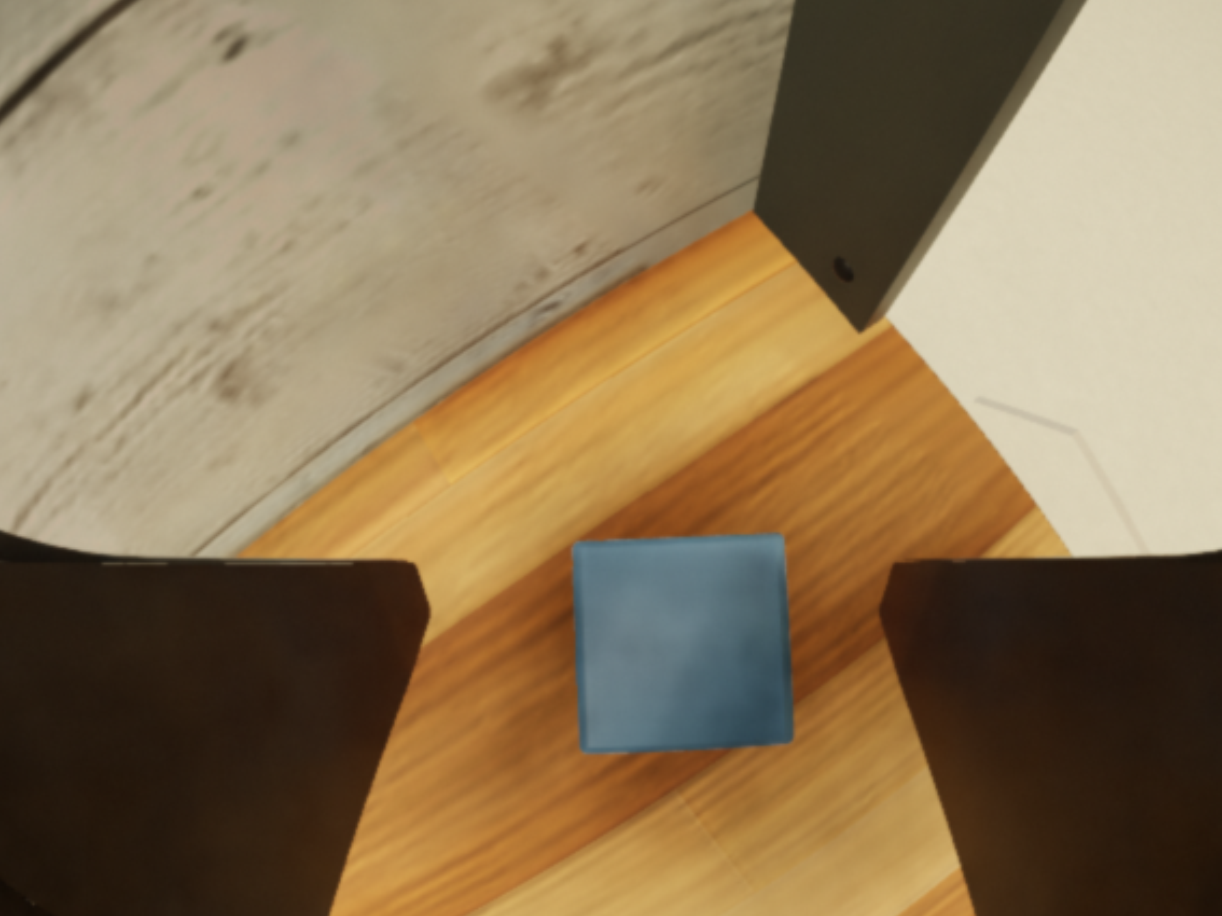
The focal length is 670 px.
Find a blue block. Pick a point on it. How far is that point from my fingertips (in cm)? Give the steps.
Where the fingertips would meet: at (653, 588), depth ≈ 10.2 cm
Blue block: at (705, 628), depth ≈ 8.8 cm
Ahead = object depth − fingertip depth = 8.8 − 10.2 = -1.4 cm
Right of the fingertips ≈ 0.7 cm
Down from the fingertips ≈ 0.4 cm
Total distance = √(ahead² + right² + down²) = √((-1.4)² + 0.7² + 0.4²) = 1.6 cm
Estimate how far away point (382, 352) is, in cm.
12.3
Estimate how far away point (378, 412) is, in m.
0.14
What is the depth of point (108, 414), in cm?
8.1
